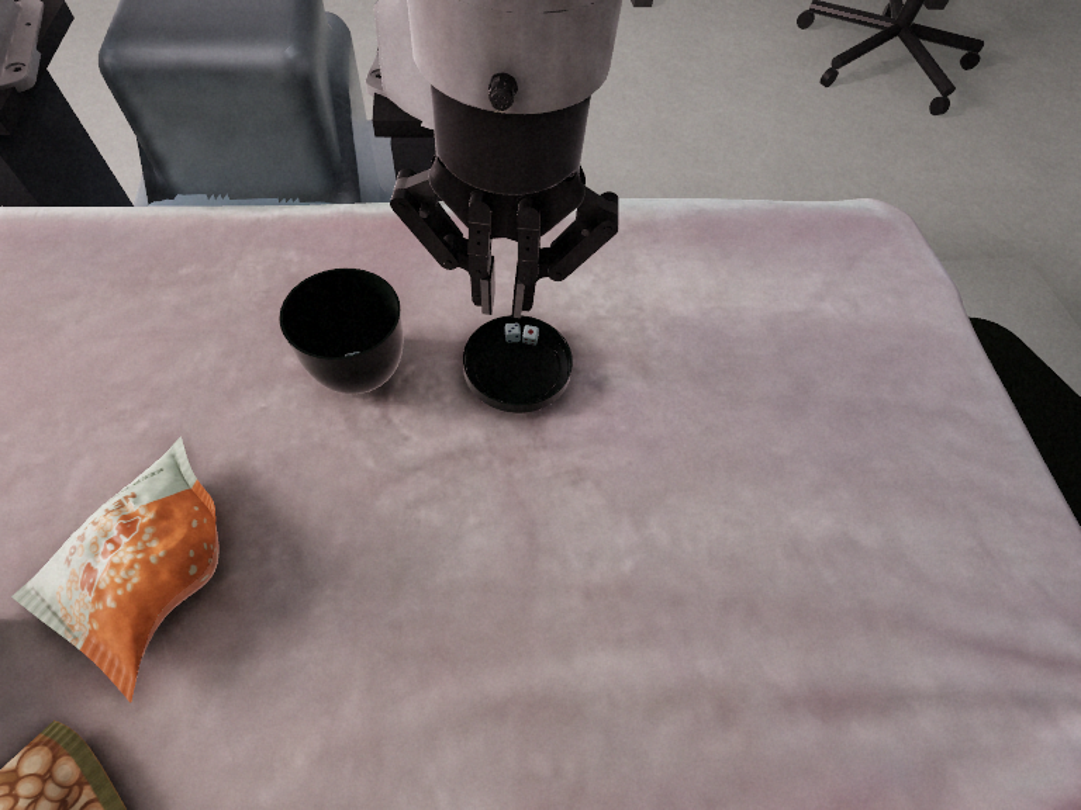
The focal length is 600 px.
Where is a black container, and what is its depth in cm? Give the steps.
Position in the image: (493, 369)
Edges: (463, 364), (572, 364)
Size in the image = 572 − 463 = 109 px
True size ≈ 8.3 cm
Depth = focal length × true size / size in the image = 600 × 8.3 / 109 = 45.7 cm
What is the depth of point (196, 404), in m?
0.43
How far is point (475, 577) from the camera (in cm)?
38.0
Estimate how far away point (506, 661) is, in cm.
35.6
